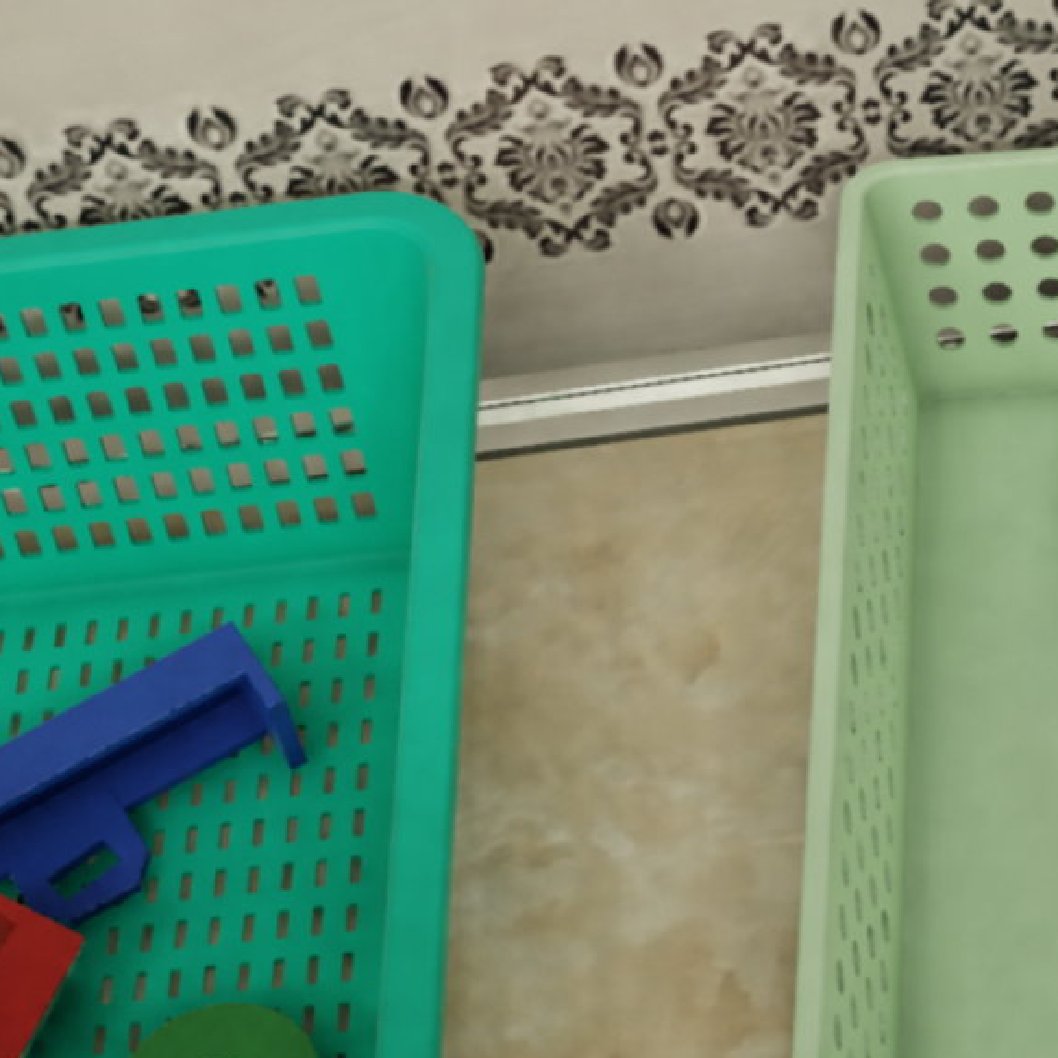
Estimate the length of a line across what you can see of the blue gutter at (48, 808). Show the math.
Actual size ≈ 5.1 cm
Endpoints: (11, 739), (104, 911)
Size in the image = √((104 - 11)² + (911 - 739)²) = 196 px
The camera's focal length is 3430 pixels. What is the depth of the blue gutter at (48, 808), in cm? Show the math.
Distance from the camera = focal length · actual size / size in the image = 3430 · 5.1 / 196 = 89.2 cm
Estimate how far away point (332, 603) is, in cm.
94.8
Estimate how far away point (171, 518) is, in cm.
98.3
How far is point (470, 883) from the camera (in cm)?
88.3
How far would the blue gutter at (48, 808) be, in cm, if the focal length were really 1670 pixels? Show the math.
Distance from the camera = focal length · actual size / size in the image = 1670 · 5.1 / 196 = 43.5 cm
